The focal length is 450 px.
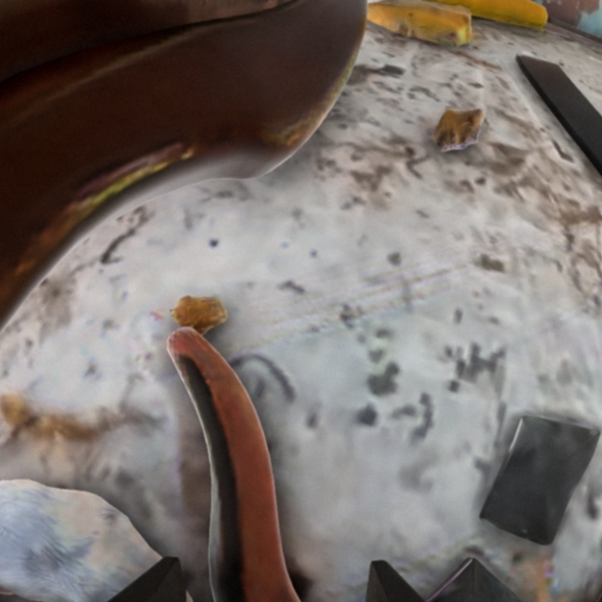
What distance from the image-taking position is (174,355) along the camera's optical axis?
12.8cm

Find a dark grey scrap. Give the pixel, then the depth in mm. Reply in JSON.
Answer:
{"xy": [542, 502], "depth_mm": 107}

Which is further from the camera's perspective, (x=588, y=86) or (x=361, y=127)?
(x=588, y=86)

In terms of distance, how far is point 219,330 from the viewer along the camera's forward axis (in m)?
0.144

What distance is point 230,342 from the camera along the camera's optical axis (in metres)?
0.142

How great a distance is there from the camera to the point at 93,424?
12.4 cm

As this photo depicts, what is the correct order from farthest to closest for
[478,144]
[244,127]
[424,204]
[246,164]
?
1. [478,144]
2. [424,204]
3. [246,164]
4. [244,127]

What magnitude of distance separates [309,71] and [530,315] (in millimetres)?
126

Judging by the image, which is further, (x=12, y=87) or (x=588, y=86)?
(x=588, y=86)

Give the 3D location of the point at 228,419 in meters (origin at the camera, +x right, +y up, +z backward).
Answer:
(-0.018, -0.031, -0.112)

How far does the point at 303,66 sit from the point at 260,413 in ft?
0.428

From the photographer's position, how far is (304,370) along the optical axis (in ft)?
0.447

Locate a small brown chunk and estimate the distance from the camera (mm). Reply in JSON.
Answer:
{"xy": [451, 137], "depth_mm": 187}

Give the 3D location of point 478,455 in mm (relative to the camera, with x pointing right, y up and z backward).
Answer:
(52, -46, -120)

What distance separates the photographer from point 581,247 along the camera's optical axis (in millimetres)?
165

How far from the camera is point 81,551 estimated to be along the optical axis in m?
0.088

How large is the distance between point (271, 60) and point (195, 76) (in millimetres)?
41

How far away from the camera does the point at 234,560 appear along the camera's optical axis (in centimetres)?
9.0

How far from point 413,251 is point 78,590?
0.152m
